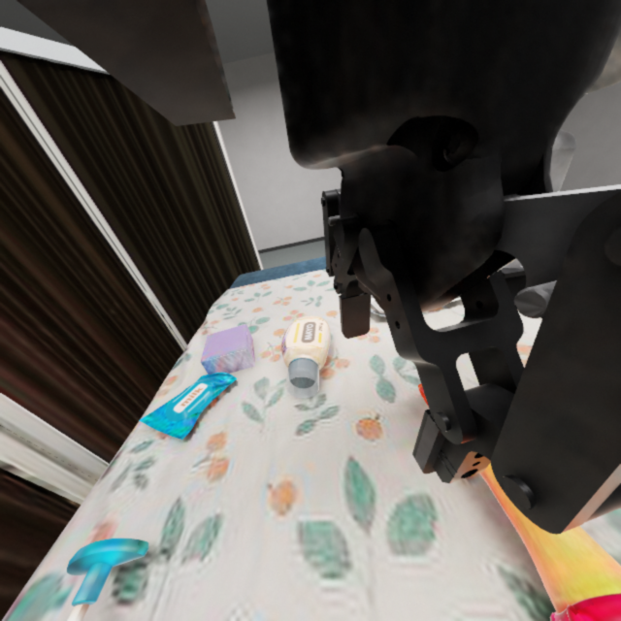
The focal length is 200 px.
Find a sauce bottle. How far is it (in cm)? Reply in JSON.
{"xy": [301, 334], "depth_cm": 31.5}
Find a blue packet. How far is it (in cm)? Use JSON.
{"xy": [186, 410], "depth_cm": 25.4}
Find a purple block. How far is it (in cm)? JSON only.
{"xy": [230, 357], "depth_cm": 30.9}
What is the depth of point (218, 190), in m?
0.86
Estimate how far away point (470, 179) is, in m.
0.04
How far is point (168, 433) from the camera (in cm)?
24.0
